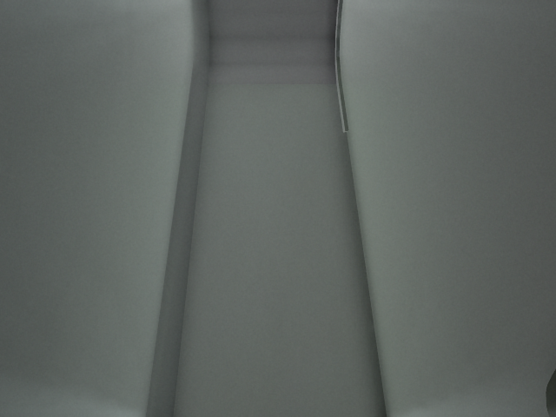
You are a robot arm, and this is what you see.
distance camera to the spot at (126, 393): 171 mm
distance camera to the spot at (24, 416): 98 mm
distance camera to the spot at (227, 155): 300 mm
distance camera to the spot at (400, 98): 194 mm
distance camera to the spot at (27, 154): 99 mm
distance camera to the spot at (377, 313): 233 mm
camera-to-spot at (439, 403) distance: 151 mm
